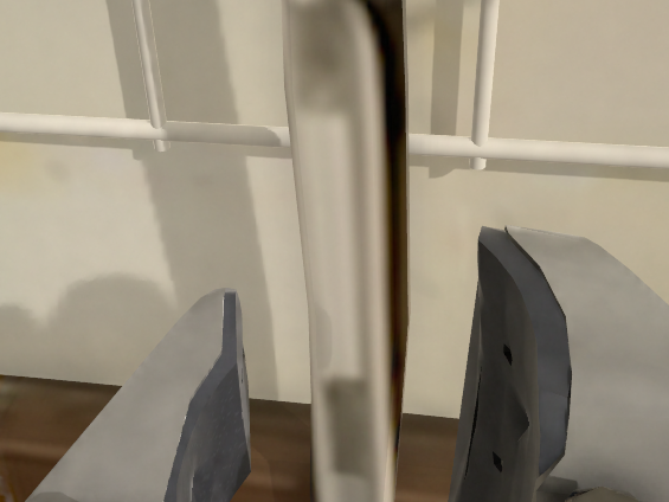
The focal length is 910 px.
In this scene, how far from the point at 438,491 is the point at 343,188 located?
87 millimetres

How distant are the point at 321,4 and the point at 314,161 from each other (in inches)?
0.97

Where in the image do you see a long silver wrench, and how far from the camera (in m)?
(364,137), 0.133 m

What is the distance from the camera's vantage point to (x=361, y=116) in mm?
130

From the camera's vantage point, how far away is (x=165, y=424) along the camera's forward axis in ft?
0.327

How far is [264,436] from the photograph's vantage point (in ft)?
0.665

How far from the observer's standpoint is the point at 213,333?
4.32 inches

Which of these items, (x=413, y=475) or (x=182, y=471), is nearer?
(x=182, y=471)

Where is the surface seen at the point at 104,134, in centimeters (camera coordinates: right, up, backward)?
(-4.3, 2.2, -16.7)

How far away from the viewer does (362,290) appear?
15.0 cm

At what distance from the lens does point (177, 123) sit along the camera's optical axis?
0.165 m

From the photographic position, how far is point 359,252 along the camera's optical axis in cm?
14.6

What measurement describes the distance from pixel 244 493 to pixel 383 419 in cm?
5.2

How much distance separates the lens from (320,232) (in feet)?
0.473

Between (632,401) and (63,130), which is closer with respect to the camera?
(632,401)

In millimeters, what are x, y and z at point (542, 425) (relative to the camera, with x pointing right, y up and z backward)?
(18, -15, -80)

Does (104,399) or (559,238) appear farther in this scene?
(104,399)

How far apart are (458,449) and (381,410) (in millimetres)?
43
